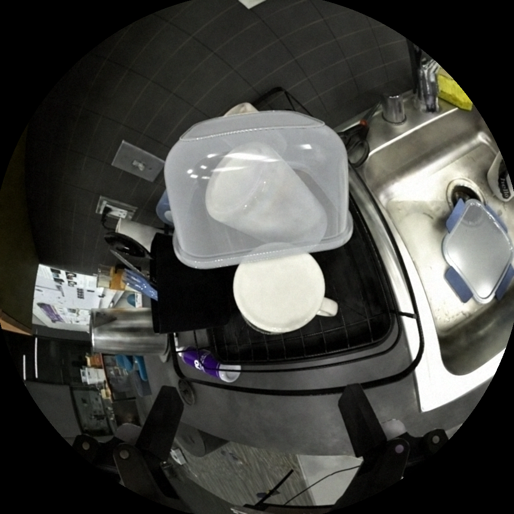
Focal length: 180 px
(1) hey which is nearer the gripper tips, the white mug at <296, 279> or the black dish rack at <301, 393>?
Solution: black dish rack
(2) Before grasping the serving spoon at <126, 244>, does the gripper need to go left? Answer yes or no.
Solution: Yes
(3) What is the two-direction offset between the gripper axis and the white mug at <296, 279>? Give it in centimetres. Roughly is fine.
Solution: right: 3, up: 4
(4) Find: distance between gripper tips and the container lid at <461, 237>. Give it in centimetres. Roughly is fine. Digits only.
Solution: 41
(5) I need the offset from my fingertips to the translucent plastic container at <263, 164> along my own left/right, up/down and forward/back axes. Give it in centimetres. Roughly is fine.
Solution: right: 0, up: 12, forward: 4
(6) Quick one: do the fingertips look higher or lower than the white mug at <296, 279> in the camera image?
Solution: Lower
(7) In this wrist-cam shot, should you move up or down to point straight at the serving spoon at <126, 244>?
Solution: up
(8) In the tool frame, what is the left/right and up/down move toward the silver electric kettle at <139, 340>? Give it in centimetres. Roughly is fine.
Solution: left: 31, down: 21
